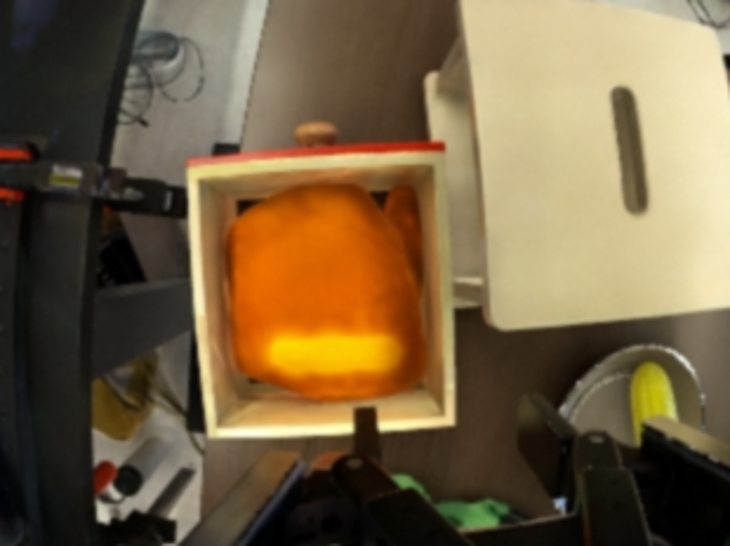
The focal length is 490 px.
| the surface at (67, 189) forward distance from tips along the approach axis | 51 mm. |
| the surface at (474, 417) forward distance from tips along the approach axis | 132 mm. |
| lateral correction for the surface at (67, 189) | Left 170 mm. |
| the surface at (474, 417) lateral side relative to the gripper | Right. |
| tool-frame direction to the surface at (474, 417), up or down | Down. |
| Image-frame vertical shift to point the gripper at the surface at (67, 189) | Up. |
